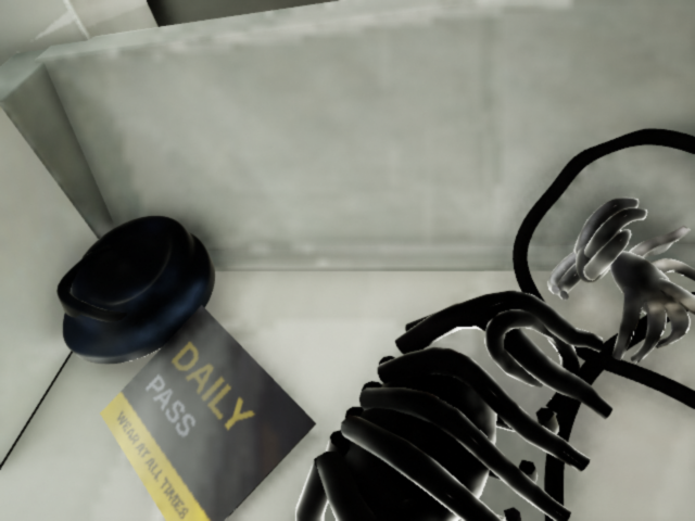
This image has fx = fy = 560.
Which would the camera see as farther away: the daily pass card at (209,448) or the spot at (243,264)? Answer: spot at (243,264)
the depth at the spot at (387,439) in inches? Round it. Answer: 4
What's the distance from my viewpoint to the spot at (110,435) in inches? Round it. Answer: 6
